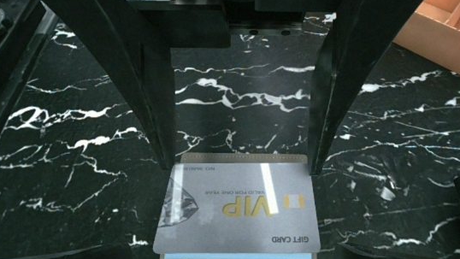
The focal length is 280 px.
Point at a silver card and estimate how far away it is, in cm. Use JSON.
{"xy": [279, 201], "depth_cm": 16.1}
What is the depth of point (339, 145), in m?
0.245
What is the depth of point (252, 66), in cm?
30.7
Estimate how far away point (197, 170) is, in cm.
17.4
